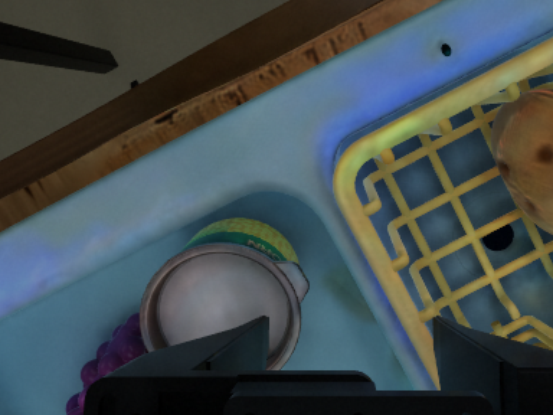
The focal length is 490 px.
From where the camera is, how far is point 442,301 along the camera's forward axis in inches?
9.45

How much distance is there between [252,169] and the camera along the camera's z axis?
18.9 cm

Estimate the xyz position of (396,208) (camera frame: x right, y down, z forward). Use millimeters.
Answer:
(61, 0, 241)

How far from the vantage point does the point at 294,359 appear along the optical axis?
268 mm

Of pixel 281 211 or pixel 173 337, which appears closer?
pixel 173 337

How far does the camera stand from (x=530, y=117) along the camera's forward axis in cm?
18.3

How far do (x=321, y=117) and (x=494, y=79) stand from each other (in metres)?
0.07

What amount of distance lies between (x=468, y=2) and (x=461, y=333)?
0.12m

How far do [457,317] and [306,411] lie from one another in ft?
0.57

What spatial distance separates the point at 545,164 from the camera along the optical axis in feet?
0.61

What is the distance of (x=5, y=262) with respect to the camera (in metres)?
0.20

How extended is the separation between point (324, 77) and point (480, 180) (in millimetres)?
100

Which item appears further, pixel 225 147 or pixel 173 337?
pixel 173 337

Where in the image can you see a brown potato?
(542, 173)

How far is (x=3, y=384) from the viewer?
28.2cm

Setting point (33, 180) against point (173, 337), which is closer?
point (173, 337)

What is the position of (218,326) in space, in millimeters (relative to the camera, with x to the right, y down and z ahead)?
(-24, 50, 215)

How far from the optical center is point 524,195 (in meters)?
0.20
